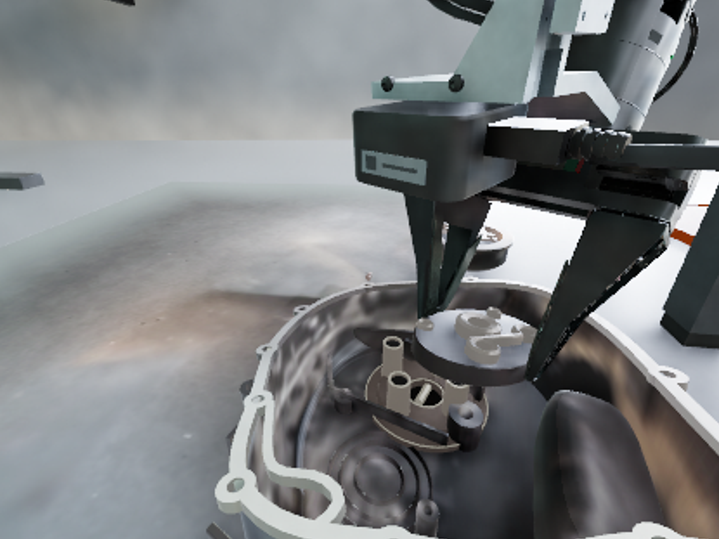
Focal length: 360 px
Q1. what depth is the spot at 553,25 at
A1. 7.8 centimetres

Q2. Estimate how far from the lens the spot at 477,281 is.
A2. 32.5 centimetres

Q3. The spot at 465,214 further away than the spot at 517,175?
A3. yep

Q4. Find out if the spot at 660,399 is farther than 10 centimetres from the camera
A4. yep

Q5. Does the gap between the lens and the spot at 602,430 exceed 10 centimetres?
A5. yep

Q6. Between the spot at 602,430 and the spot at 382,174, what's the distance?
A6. 17.7 centimetres

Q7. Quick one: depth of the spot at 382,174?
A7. 11.2 centimetres

